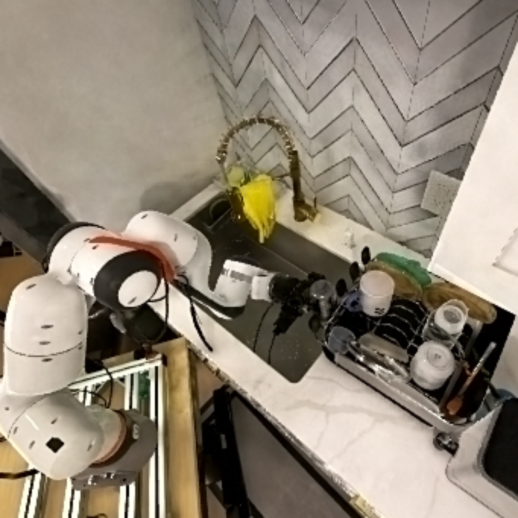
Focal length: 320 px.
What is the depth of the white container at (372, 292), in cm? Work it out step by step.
Physical size ≈ 11.3 cm
Edge pixels: (365, 312), (376, 270)
Size in the image = √((376 − 365)² + (312 − 270)²) = 43 px
Depth = focal length × physical size / size in the image = 320 × 11.3 / 43 = 84.1 cm
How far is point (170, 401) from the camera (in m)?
0.996
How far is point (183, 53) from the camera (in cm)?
97.1
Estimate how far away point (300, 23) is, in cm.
75.3
